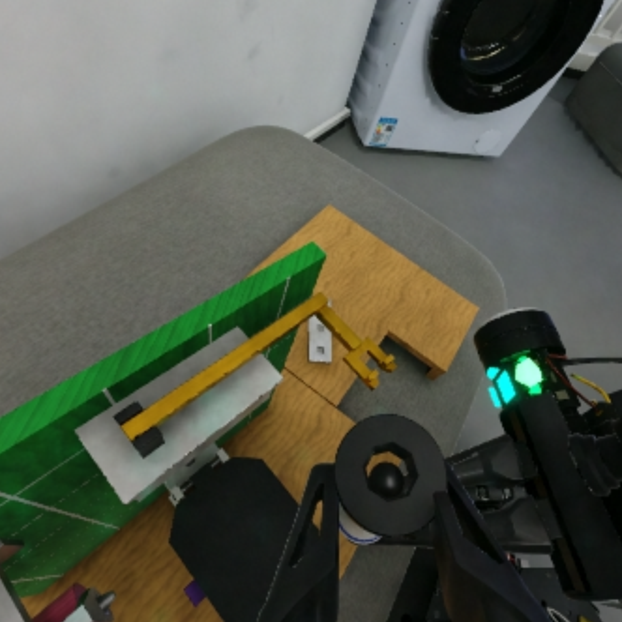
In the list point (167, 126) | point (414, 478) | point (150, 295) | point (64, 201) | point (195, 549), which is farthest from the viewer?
point (167, 126)

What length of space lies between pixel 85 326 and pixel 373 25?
1.130 m

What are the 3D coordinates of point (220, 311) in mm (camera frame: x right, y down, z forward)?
(-34, 0, 153)

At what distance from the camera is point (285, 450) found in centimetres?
35.8

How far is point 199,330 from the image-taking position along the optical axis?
0.148 metres

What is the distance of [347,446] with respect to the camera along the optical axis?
0.086 meters

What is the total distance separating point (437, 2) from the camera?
2.812ft

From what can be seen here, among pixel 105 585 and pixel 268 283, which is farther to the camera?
pixel 105 585

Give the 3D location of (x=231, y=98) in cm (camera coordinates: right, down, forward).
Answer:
(-15.3, -41.9, 76.3)

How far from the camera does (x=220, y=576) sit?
247mm

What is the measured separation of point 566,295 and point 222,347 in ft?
4.008

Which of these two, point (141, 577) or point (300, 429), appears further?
point (300, 429)

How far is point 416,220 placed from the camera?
24.19 inches

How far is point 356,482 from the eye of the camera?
0.082 metres

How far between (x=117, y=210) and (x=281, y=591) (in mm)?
535

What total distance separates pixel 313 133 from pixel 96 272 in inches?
34.03

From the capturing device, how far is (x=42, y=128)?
516 millimetres
